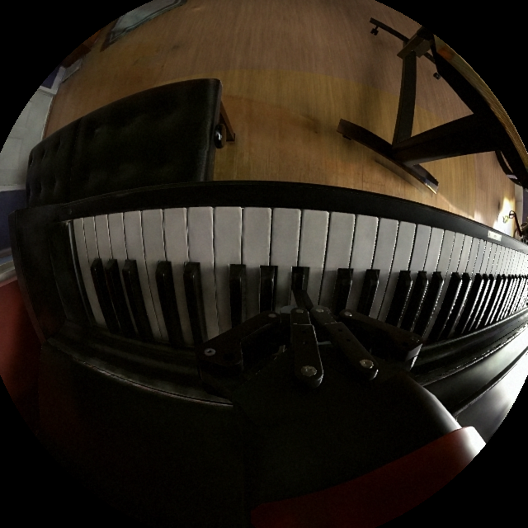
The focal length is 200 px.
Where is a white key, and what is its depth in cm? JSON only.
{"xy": [258, 242], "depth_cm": 15.9}
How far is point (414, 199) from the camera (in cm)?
83.1
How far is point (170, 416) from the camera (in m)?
0.118
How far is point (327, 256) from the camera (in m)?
0.162
